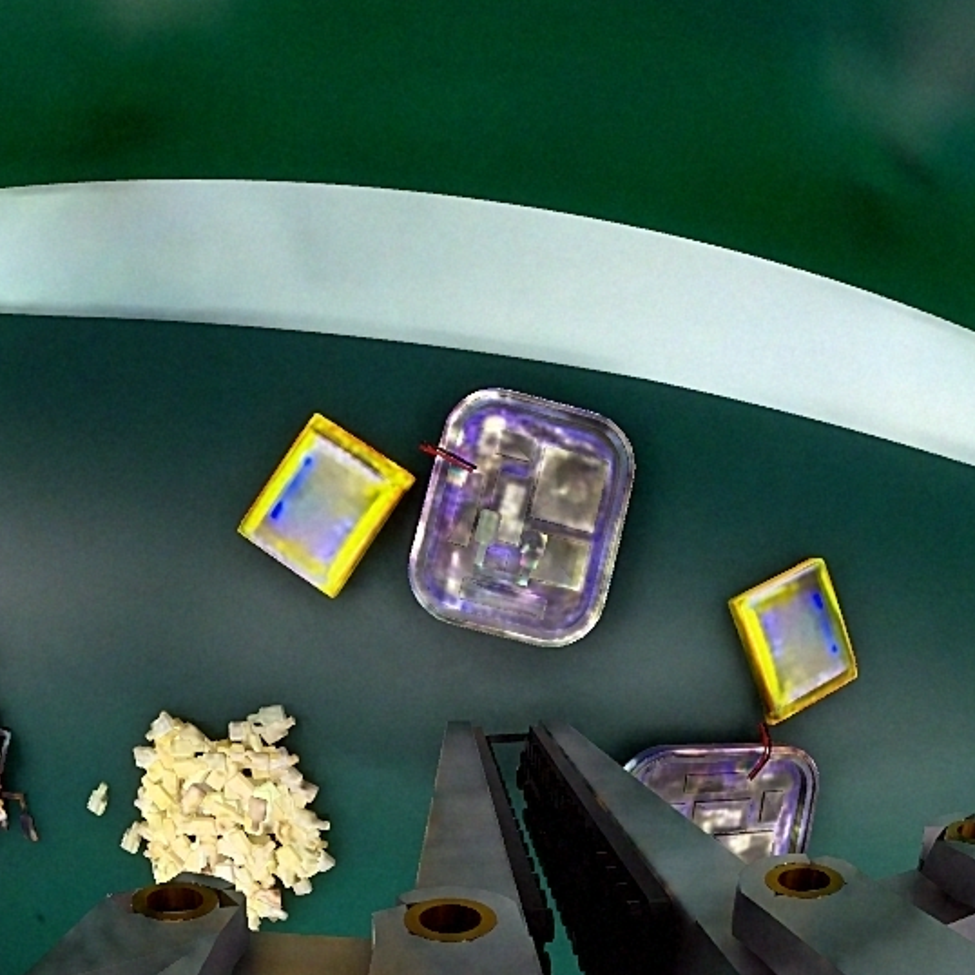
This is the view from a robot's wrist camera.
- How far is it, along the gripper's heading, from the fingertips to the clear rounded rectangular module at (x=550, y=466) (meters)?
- 0.016 meters
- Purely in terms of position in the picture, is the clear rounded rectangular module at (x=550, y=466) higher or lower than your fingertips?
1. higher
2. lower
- 1.
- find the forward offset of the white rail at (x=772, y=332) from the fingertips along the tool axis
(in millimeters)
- 21 millimeters
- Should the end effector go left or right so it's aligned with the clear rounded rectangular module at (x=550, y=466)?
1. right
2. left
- 1.
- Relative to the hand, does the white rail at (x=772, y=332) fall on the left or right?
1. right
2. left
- 1.
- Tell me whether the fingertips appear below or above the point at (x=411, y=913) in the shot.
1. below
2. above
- 2.
